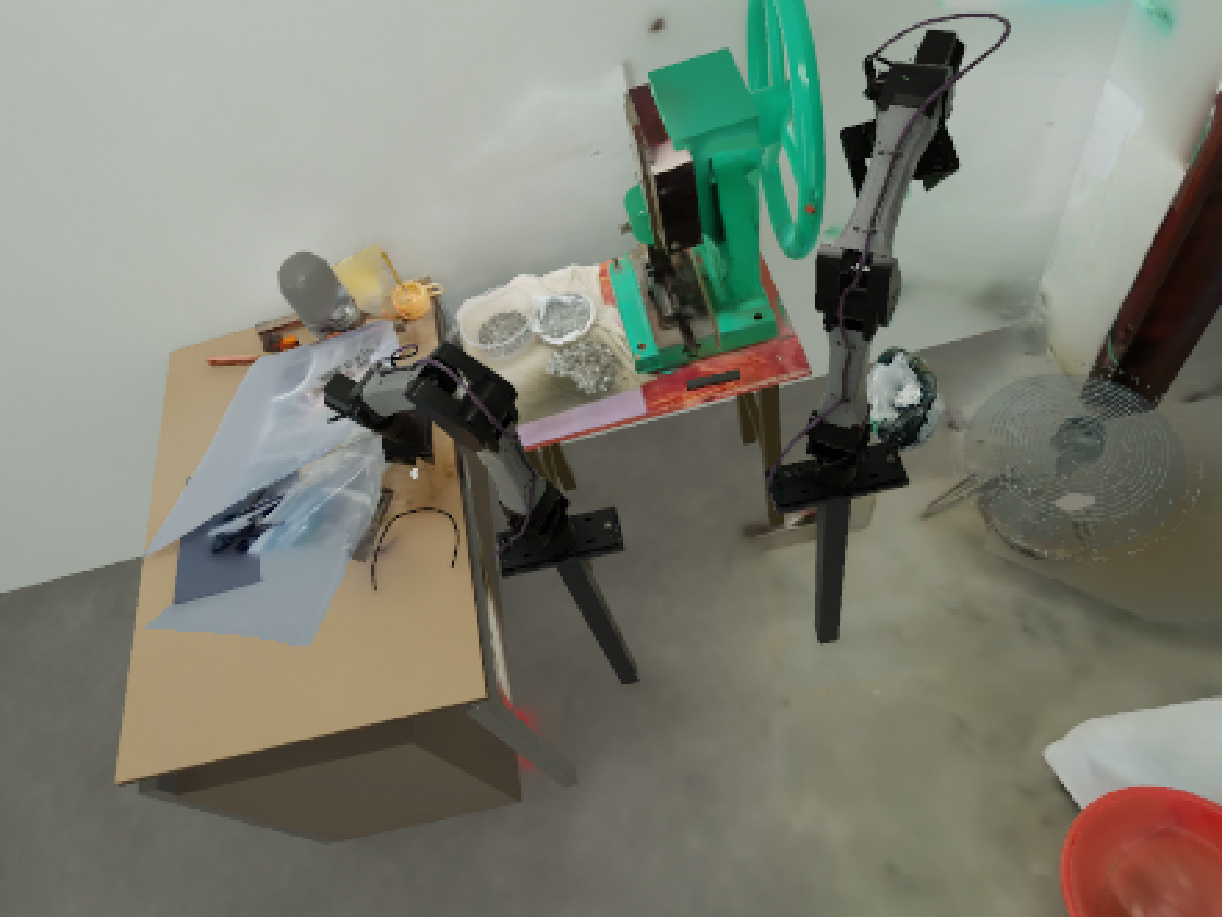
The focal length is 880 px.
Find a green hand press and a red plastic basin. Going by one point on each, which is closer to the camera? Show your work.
Green hand press: at (735, 126), depth ≈ 125.5 cm
Red plastic basin: at (1129, 887), depth ≈ 157.0 cm
Comparison: 125.5 < 157.0
Answer: green hand press
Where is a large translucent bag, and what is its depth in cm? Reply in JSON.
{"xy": [275, 447], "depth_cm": 159.7}
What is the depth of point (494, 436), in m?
1.181
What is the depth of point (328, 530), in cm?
154.1
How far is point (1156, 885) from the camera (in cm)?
156.3
